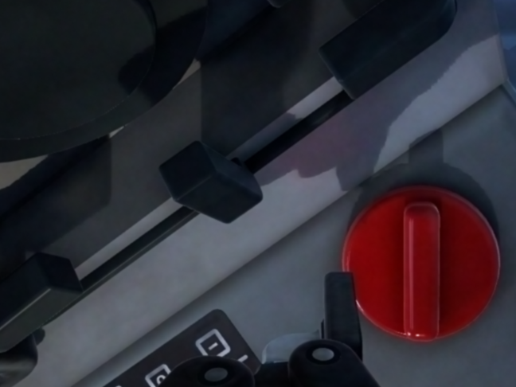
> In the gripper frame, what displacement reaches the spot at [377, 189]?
Left 1.3 cm, then up 1.9 cm, then forward 3.4 cm
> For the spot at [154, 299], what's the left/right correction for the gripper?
Left 7.5 cm
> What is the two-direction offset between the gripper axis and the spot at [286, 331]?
Left 3.9 cm, then down 2.3 cm
